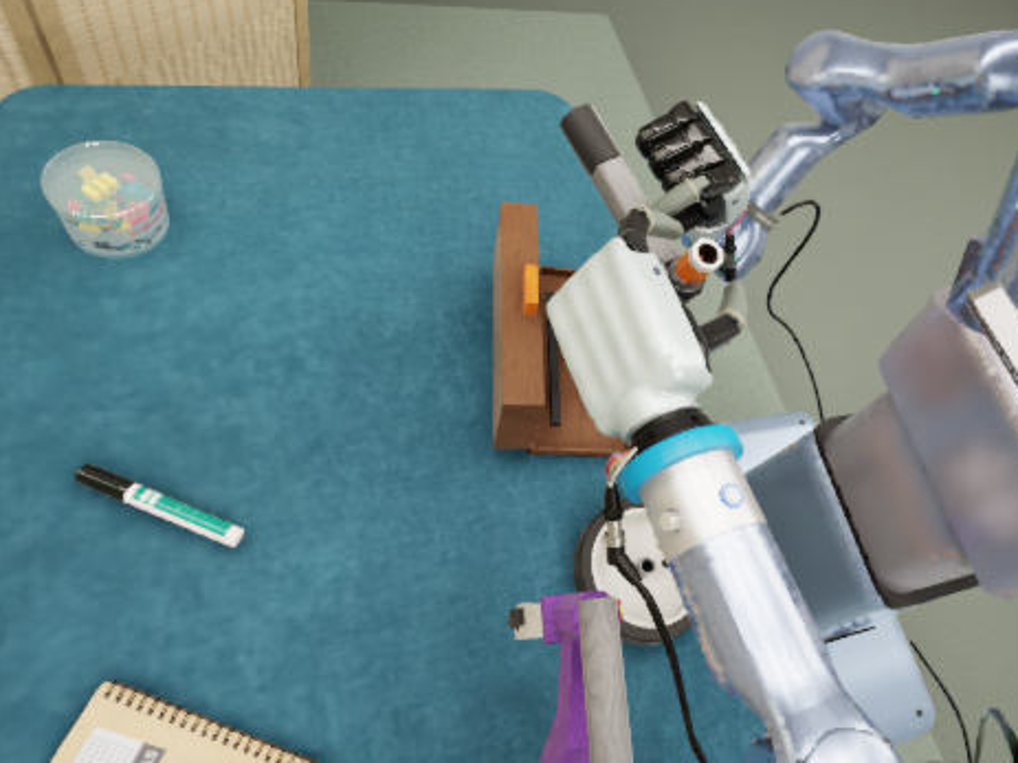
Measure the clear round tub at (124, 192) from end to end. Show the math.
True size ≈ 11.8 cm
Endpoints: (90, 140), (120, 259)
Size in pixels = √((120 − 90)² + (259 − 140)²) = 123 px
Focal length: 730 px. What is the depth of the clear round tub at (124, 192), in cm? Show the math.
Distance from the camera = focal length × true size ÷ size in pixels = 730 × 11.8 ÷ 123 = 70.0 cm
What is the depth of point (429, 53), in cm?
217.9
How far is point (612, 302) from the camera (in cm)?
42.7
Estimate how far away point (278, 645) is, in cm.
62.5
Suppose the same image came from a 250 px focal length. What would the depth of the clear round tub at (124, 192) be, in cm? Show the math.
Distance from the camera = focal length × true size ÷ size in pixels = 250 × 11.8 ÷ 123 = 24.0 cm
